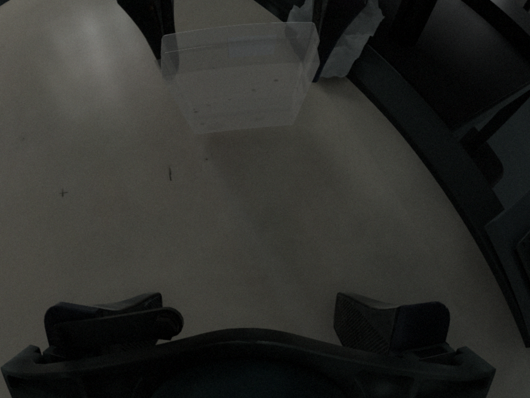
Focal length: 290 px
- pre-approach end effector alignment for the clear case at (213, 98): Left 2.4 cm; up 12.7 cm
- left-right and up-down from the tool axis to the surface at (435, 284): Right 15.8 cm; down 1.0 cm
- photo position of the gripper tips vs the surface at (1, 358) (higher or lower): Higher
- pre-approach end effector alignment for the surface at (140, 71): Left 12.4 cm; up 20.3 cm
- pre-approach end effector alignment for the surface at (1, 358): Left 22.0 cm; down 7.6 cm
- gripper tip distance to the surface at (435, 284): 16.7 cm
